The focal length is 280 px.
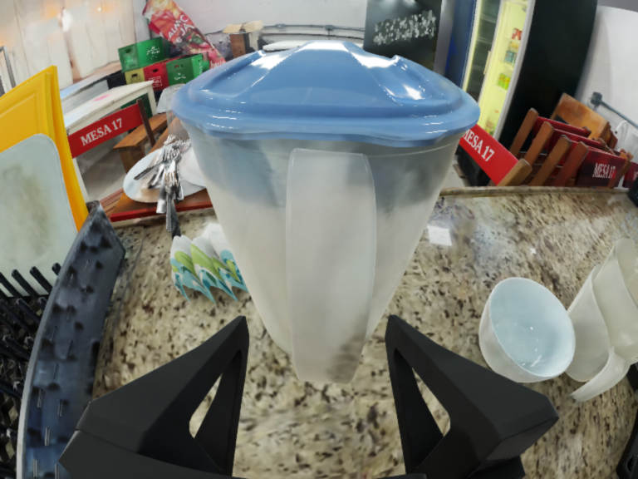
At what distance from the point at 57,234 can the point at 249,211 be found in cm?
34.1

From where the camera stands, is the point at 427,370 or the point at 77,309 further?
the point at 77,309

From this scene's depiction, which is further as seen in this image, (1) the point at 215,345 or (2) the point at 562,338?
(2) the point at 562,338

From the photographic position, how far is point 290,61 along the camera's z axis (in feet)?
0.308

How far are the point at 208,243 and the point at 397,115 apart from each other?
321 mm

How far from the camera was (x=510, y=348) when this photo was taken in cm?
26.2

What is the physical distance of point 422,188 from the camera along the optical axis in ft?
0.371

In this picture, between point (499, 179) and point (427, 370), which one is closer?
point (427, 370)

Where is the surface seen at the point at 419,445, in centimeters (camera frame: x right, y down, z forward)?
(3.6, 7.3, 7.5)

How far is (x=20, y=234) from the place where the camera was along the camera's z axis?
232 millimetres

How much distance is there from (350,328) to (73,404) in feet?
1.045

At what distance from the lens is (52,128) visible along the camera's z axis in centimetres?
21.0

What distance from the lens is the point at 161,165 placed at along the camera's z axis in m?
0.492

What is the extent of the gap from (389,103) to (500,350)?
240 millimetres

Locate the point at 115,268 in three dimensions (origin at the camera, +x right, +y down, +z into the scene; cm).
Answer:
(-29.9, 4.2, 33.0)

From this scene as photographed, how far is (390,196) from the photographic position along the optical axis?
107 millimetres

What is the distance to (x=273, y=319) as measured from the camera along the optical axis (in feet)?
0.688

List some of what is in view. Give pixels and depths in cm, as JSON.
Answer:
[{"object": "yellow cutting board", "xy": [27, 124], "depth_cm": 18.9}, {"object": "pale blue bowl", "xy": [520, 348], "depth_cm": 26.0}, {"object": "patterned cloth", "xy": [202, 256], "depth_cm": 31.7}]
